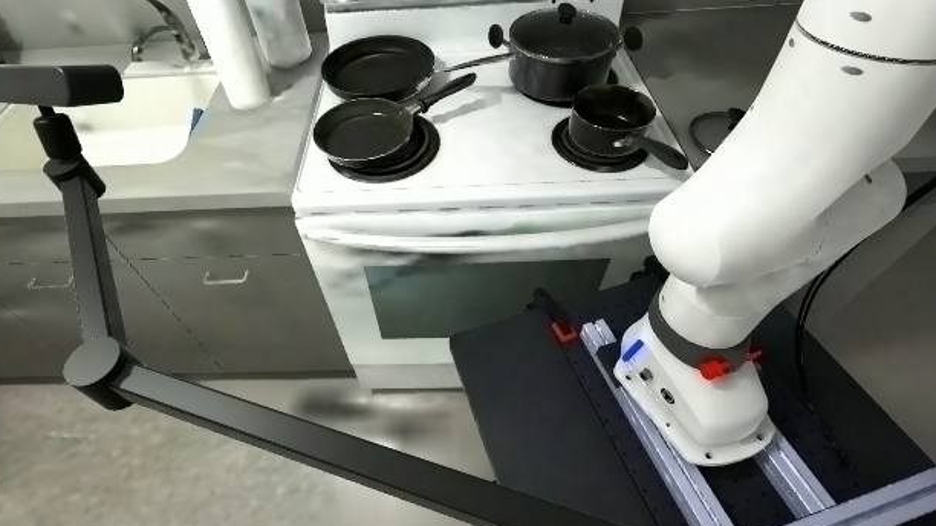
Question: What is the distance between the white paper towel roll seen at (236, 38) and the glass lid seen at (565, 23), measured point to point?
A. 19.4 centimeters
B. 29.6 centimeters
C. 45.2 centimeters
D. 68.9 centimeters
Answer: D

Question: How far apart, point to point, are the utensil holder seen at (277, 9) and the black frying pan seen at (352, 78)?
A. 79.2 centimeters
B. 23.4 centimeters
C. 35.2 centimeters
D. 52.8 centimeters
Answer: B

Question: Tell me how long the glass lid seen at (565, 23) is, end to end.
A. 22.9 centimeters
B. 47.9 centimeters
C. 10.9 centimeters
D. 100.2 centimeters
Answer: A

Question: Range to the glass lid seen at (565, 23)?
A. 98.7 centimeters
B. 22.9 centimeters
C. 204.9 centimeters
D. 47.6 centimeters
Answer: A

